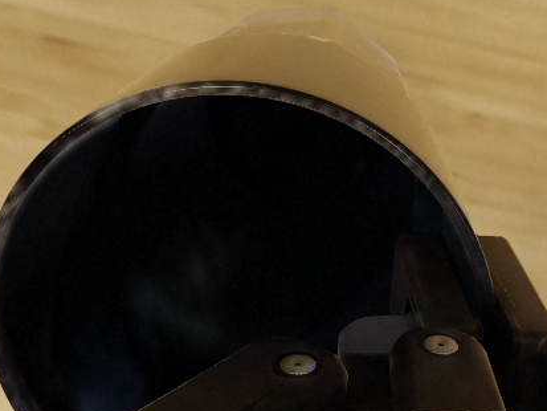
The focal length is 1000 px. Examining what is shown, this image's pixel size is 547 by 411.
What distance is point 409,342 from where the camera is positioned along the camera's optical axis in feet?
0.412

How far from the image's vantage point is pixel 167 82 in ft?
0.453

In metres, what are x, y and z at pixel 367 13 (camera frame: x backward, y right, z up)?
(-0.357, 0.033, 0.066)

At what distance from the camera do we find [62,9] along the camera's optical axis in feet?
1.199

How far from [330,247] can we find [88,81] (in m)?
0.167

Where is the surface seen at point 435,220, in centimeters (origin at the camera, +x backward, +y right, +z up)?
(-19.1, 3.0, -0.3)

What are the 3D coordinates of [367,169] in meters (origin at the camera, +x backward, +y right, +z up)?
(-0.266, 0.025, 0.009)

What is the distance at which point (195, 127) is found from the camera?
255 millimetres

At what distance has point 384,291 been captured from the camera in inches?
7.99

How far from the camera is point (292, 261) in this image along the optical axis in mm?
239

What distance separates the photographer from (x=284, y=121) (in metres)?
0.267

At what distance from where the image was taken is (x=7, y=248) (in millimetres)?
151

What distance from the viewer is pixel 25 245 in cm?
16.0
